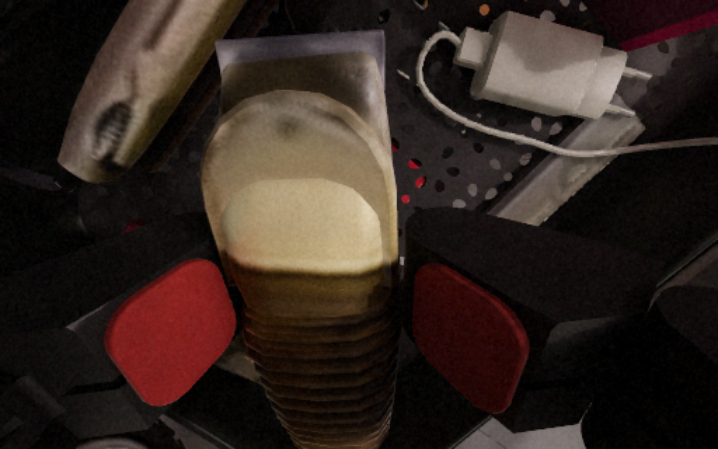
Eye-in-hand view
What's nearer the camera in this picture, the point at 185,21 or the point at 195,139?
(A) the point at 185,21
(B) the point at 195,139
(A)
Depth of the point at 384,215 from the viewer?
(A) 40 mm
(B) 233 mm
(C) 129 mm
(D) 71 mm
(D)
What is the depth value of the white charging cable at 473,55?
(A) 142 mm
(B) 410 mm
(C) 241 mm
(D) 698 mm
(A)
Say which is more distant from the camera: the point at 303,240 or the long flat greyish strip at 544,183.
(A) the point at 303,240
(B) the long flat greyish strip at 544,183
(B)
